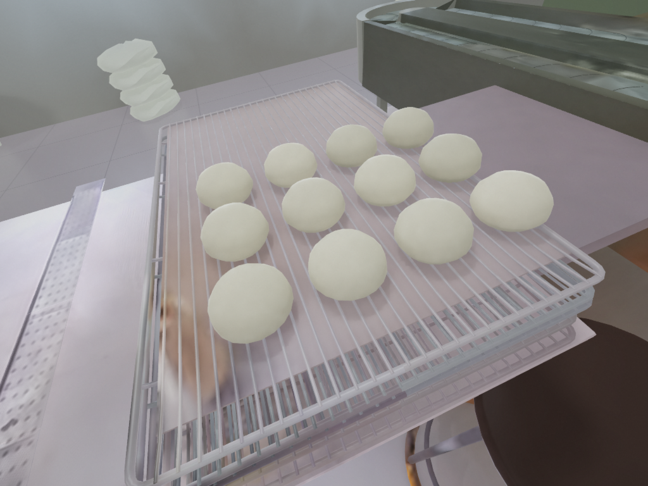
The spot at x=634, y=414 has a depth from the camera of 13.1 inches.
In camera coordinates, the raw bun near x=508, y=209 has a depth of 10.3 inches.
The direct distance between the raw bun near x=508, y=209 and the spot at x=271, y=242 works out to 9.5 inches.
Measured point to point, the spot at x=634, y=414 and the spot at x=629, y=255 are 15.8 inches apart.
